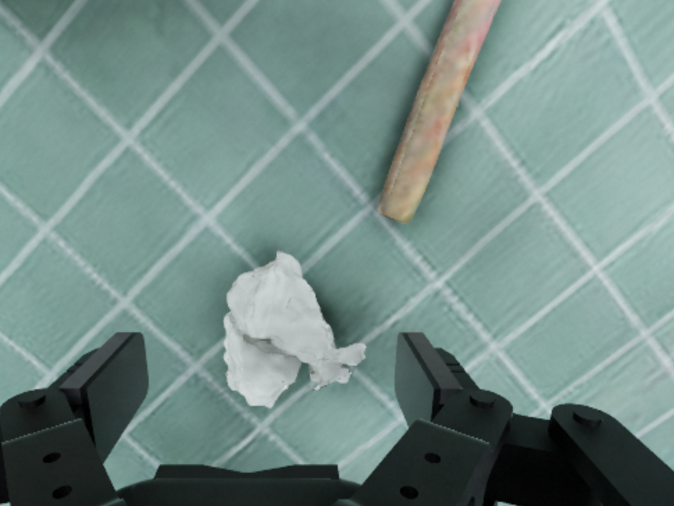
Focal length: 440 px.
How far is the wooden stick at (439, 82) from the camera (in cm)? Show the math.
Physical span ≈ 1.3 cm
Edges: (424, 76), (462, 92)
Apparent span = √((462 − 424)² + (92 − 76)²) = 41 px
Depth = focal length × physical span ÷ apparent span = 440 × 1.3 ÷ 41 = 14.0 cm
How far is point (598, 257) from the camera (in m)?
0.168
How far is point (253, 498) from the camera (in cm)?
6.8
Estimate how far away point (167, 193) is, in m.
0.162
